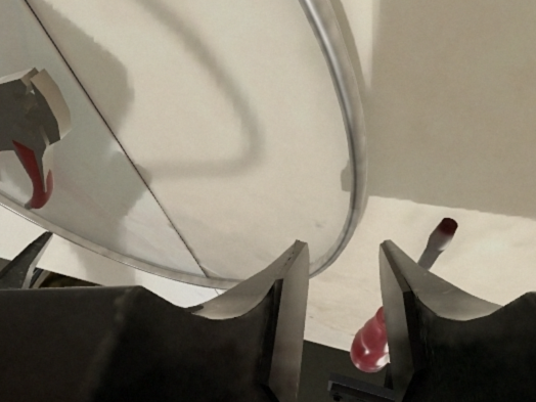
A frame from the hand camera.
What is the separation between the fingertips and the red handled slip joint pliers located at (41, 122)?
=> around 166 millimetres
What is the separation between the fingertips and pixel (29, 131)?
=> around 174 millimetres
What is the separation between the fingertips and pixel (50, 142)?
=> around 172 millimetres
